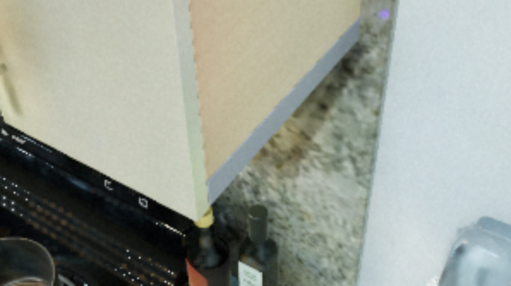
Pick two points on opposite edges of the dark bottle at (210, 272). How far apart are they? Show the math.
Actual size ~ 6.8 cm
Edges: (188, 275), (231, 271)
Apparent size = sqrt((231 - 188)**2 + (275 - 271)**2) = 43 px
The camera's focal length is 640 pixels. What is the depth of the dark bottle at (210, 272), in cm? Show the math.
Distance from the camera = focal length * actual size / apparent size = 640 * 6.8 / 43 = 101.2 cm
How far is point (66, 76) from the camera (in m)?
0.511
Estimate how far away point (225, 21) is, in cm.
45.0
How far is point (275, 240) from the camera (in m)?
1.018
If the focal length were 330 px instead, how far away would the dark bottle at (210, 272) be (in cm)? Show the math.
Distance from the camera = focal length * actual size / apparent size = 330 * 6.8 / 43 = 52.2 cm
